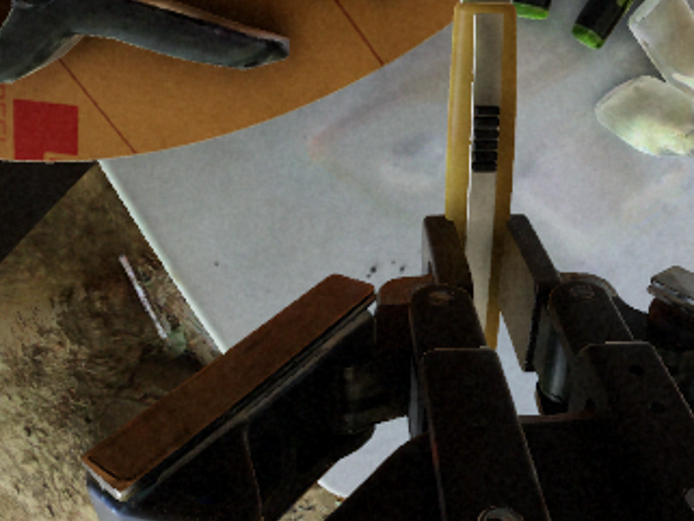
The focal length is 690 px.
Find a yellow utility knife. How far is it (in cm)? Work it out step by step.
Position in the image: (496, 76)
Edges: (451, 66), (516, 69)
Size in pixels = sqrt((516 - 451)^2 + (69 - 66)^2) = 65 px
Actual size ≈ 1.4 cm
Depth = focal length * actual size / size in pixels = 690 * 1.4 / 65 = 14.9 cm
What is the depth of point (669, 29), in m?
0.291
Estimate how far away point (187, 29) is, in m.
0.210
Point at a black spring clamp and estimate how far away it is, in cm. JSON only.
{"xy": [55, 18], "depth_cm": 20.5}
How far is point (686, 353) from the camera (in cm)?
11.5
